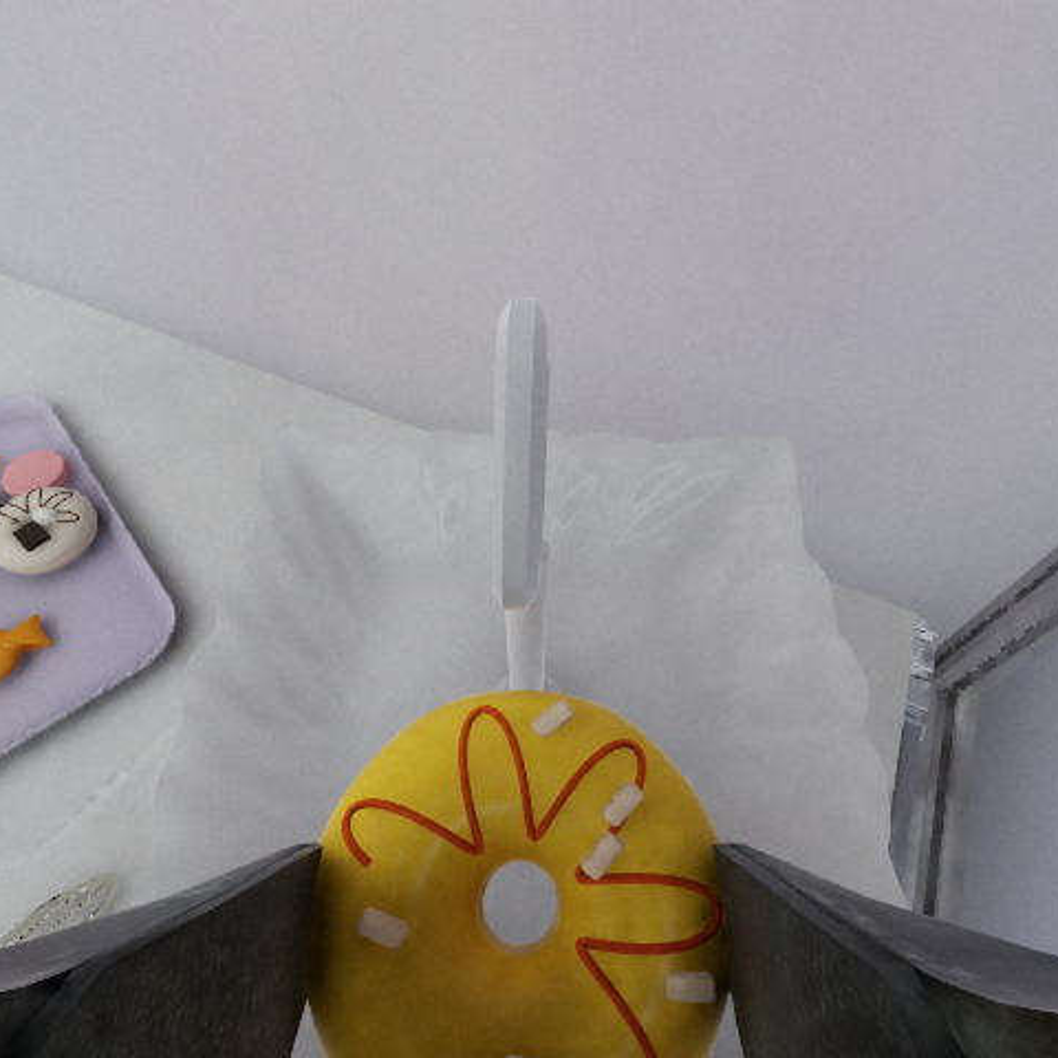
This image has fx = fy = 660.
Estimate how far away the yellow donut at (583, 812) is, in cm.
9.9
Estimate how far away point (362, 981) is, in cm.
9.1
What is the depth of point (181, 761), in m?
0.139
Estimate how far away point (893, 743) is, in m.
0.404
